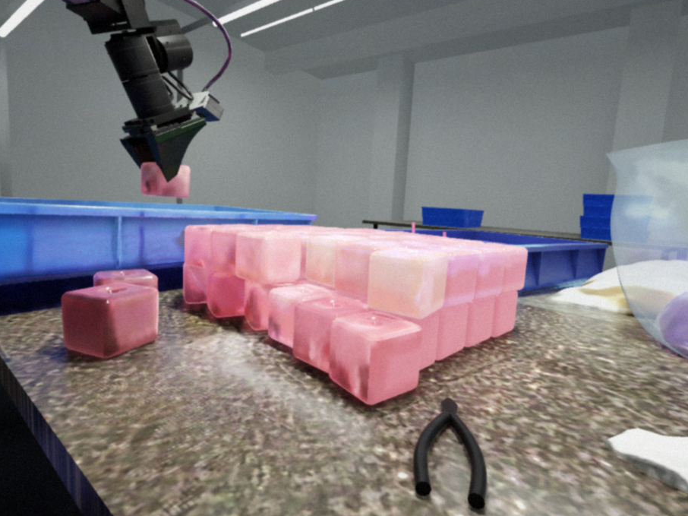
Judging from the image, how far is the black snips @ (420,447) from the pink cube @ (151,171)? 56.9 centimetres
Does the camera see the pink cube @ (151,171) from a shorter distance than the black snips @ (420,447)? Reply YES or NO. NO
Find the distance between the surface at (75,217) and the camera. 47.6 centimetres
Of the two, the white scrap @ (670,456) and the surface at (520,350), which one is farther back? the surface at (520,350)
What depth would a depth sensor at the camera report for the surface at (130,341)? 35.0 centimetres
